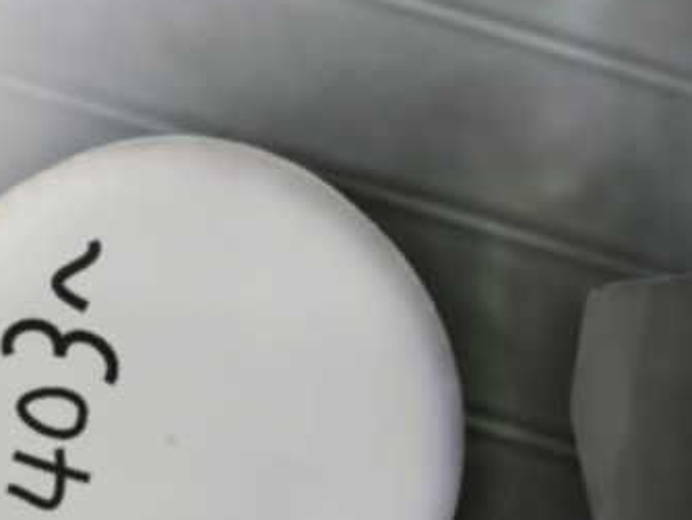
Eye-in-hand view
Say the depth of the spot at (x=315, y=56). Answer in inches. About 5.4 in
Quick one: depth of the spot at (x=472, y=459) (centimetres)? About 13.9 cm
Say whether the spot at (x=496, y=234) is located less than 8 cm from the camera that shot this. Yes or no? No
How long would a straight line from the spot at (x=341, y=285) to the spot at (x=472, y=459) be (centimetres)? About 3.2 cm
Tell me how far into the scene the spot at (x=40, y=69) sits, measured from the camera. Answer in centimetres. About 13.4 cm
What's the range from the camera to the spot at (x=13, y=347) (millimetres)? About 110 mm
